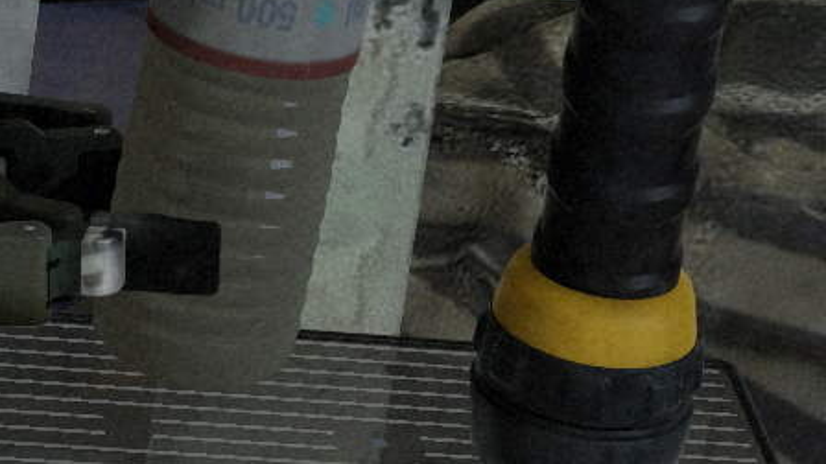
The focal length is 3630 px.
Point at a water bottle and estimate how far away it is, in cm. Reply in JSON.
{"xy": [277, 56], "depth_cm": 99.9}
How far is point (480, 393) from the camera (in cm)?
106.9
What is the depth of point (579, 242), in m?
1.044
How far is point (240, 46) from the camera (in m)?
0.997
